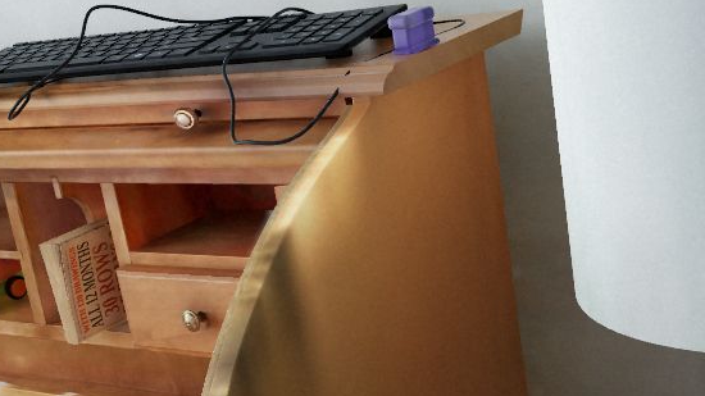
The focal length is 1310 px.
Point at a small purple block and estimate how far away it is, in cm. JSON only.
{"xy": [409, 36], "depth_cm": 102.6}
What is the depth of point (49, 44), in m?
1.308
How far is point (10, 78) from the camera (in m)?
1.212
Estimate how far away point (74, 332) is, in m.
1.314
